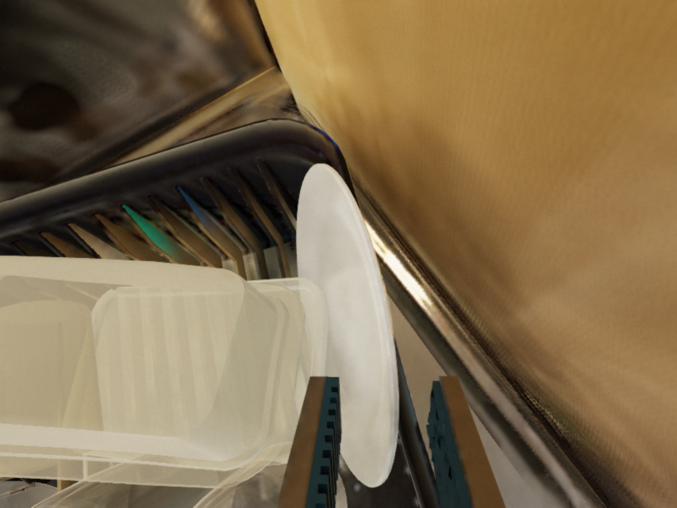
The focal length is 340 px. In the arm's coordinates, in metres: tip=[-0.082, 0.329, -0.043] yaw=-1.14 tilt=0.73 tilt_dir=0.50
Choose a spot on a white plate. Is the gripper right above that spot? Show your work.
White plate: at (365, 409)
Where the gripper would land: (384, 402)
Error right in the image ≈ -0.010 m
Error up in the image ≈ -0.007 m
Image right, in the arm's axes = (cos(yaw), sin(yaw)) = (cos(-1.14), sin(-1.14)) = (0.418, -0.909)
Image up, in the arm's axes = (-sin(yaw), cos(yaw)) = (0.909, 0.418)
Move = error right × image right + error up × image up = -0.010 × (0.418, -0.909) + (-0.007) × (0.909, 0.418) = (-0.011, 0.006) m
New position = tip + move = (-0.082, 0.329) + (-0.011, 0.006) = (-0.093, 0.335) m
Length of the move = √((-0.011)² + 0.006²) = 0.013 m
Lined up (within 0.02 m)? 0.013 < 0.02, so yes
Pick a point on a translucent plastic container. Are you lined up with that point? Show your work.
Translucent plastic container: at (125, 350)
Where the gripper would land: (384, 402)
Error right in the image ≈ -0.105 m
Error up in the image ≈ 0.018 m
Image right, in the arm's axes = (cos(yaw), sin(yaw)) = (cos(-1.14), sin(-1.14)) = (0.418, -0.909)
Image up, in the arm's axes = (-sin(yaw), cos(yaw)) = (0.909, 0.418)
Move = error right × image right + error up × image up = -0.105 × (0.418, -0.909) + 0.018 × (0.909, 0.418) = (-0.028, 0.103) m
New position = tip + move = (-0.082, 0.329) + (-0.028, 0.103) = (-0.110, 0.432) m
Length of the move = √((-0.028)² + 0.103²) = 0.107 m
Lined up (within 0.02 m)? 0.107 ≥ 0.02, so no
